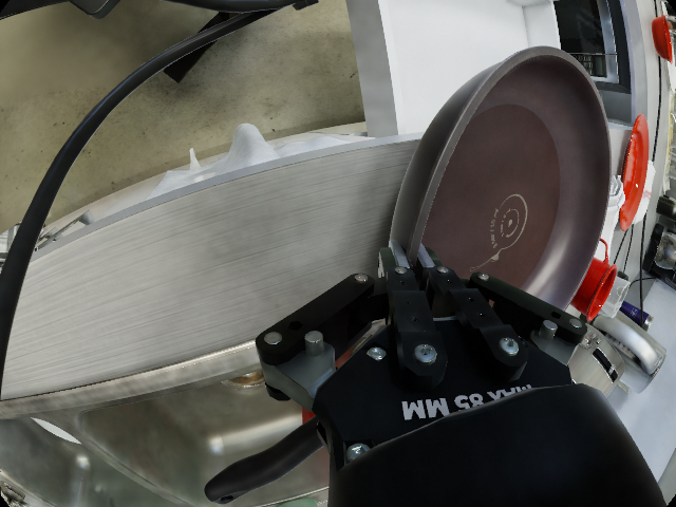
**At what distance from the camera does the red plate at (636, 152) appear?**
Its depth is about 35.5 cm.

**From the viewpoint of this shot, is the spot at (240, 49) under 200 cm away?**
yep

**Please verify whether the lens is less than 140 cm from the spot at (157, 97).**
yep

